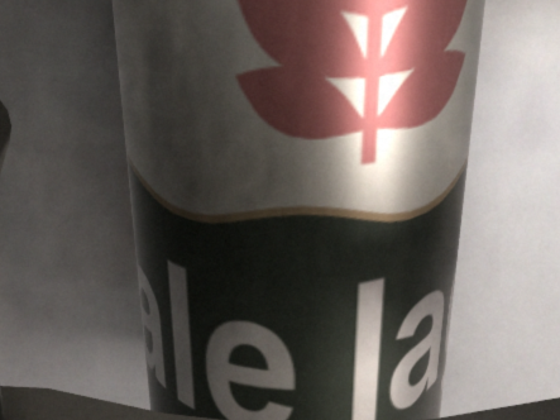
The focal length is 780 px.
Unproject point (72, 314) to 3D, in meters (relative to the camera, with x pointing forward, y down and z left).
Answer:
(0.176, 0.023, 0.047)

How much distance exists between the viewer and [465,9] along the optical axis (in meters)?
0.105

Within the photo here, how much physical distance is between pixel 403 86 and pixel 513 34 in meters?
0.066

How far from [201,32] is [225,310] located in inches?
1.63

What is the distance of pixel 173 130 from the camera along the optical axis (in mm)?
108

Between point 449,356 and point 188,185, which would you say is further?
point 449,356

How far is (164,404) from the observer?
136 mm

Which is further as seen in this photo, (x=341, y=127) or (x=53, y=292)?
(x=53, y=292)

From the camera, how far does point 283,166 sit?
10.4cm

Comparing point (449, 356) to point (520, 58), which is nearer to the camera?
point (520, 58)

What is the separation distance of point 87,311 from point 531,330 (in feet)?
0.347

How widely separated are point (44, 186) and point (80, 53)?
3.0cm

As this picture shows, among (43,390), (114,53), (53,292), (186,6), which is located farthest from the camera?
(53,292)

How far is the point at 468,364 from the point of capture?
0.634 feet

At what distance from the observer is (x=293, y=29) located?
9.6 cm

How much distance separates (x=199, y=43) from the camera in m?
0.100

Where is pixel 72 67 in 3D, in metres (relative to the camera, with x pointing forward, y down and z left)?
(0.152, -0.028, 0.040)

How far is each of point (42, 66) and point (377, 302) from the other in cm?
8.2

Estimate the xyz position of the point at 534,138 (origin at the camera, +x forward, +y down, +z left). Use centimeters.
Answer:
(16.8, -1.5, -5.5)

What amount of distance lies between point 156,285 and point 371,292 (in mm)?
35

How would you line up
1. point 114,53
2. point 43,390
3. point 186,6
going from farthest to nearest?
point 114,53 > point 186,6 > point 43,390

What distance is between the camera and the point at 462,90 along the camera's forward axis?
11.1 cm

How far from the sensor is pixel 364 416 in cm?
12.5
